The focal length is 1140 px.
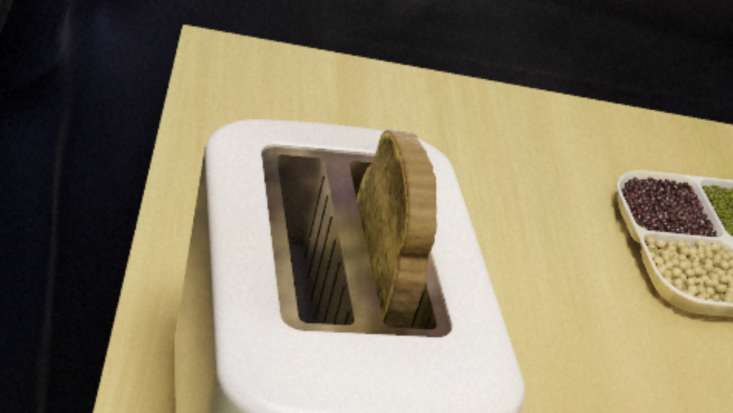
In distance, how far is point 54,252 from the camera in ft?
4.272

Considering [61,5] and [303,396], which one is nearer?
[303,396]

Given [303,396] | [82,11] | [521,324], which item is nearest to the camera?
[303,396]

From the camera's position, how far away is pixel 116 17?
1.168 meters

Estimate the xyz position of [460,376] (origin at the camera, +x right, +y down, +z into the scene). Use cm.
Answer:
(4.1, 7.5, 50.2)

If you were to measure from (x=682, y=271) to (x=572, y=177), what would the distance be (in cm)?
14.0

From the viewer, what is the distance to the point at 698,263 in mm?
861

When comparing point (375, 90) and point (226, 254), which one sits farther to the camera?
point (375, 90)

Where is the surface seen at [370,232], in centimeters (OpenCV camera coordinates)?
(0.2, 1.4, 58.7)

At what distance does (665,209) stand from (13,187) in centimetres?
64.4

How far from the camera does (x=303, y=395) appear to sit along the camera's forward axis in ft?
1.554

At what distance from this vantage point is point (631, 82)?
4.359ft

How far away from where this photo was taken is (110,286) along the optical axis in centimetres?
136.7

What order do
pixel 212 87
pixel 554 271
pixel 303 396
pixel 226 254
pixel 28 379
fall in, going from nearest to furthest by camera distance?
pixel 303 396 < pixel 226 254 < pixel 554 271 < pixel 212 87 < pixel 28 379

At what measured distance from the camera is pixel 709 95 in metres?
1.330

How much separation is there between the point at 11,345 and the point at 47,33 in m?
0.401

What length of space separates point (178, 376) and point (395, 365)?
0.196 meters

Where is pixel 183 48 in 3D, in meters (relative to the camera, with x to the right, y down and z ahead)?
(-0.158, -0.136, 0.986)

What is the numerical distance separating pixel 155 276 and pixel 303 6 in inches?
20.27

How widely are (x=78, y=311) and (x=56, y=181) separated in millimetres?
242

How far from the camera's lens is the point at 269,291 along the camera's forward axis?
0.519 meters

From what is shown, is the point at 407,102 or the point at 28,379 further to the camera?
the point at 28,379

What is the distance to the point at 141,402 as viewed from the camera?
2.187ft
